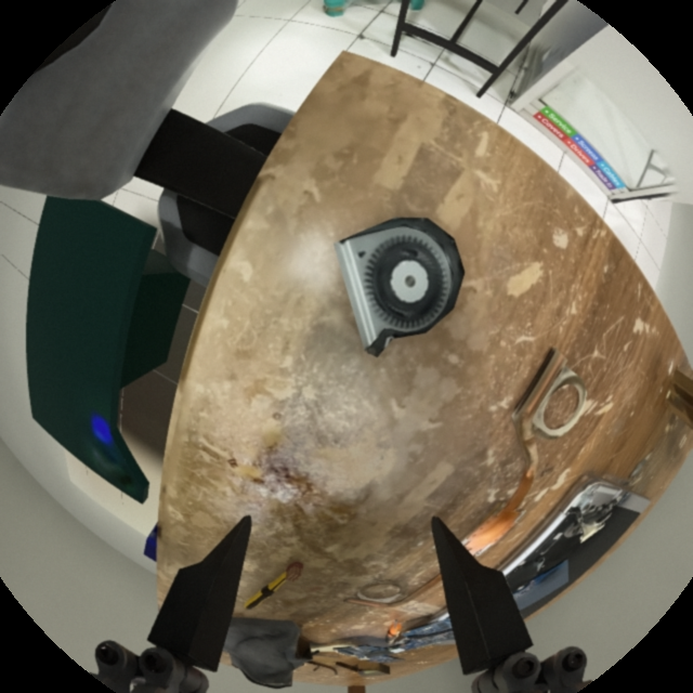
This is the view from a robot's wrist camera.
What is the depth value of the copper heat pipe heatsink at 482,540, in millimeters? 171 millimeters
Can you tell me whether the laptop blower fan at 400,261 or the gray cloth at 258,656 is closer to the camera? the laptop blower fan
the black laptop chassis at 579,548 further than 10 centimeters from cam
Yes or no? yes
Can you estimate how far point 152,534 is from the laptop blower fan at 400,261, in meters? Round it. 0.98 meters
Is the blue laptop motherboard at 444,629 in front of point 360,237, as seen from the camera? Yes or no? no
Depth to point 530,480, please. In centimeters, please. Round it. 16 centimeters
